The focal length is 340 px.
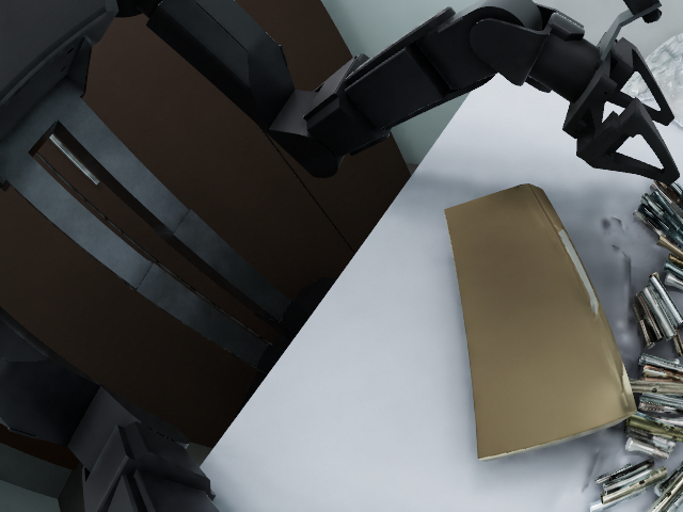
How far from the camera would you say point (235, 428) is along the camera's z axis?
1.103 feet

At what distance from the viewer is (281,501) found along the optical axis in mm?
261

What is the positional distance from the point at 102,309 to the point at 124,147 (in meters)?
0.605

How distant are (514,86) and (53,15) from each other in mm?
620

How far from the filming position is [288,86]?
442 millimetres

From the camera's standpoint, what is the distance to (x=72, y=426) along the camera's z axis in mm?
241

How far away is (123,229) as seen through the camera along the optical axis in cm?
75.4

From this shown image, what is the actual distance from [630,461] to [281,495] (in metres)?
0.303

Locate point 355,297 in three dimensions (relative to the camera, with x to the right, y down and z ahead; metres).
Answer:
(0.016, 0.045, 0.371)

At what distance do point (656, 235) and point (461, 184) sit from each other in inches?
9.43

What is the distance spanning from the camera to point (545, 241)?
240mm

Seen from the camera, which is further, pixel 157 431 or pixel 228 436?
pixel 228 436

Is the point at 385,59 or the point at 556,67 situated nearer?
the point at 556,67

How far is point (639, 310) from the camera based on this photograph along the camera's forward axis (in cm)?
20.4

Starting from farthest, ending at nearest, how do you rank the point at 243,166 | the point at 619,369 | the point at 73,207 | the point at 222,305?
1. the point at 222,305
2. the point at 243,166
3. the point at 73,207
4. the point at 619,369

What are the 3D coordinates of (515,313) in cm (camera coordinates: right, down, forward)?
(12.6, 4.1, 22.1)

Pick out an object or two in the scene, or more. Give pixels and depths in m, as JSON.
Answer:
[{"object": "metal sleeve", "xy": [633, 478], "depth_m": 0.131}, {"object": "tan box", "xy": [514, 342], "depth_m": 0.209}, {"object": "bolt", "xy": [649, 203], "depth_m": 0.230}]

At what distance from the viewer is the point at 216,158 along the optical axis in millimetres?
896
